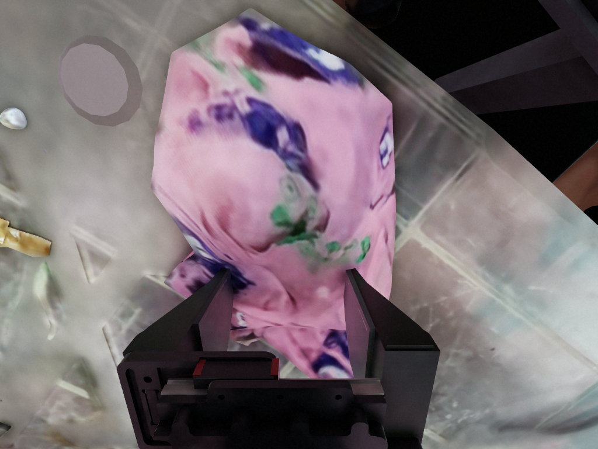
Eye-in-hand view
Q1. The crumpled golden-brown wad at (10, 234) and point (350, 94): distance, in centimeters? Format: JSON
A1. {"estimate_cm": 24.9}

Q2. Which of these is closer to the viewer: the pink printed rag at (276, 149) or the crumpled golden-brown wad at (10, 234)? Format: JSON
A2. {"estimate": "pink printed rag"}

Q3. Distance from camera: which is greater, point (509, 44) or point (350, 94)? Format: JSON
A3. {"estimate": "point (509, 44)"}

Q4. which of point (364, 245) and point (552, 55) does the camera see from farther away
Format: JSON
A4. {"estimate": "point (552, 55)"}

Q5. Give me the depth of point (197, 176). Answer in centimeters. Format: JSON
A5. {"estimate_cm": 14.9}

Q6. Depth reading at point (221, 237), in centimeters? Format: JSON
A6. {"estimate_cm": 16.0}

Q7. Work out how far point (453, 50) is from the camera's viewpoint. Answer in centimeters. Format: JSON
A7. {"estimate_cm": 44.1}

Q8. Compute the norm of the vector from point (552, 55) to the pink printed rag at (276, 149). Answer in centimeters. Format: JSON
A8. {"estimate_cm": 23.9}

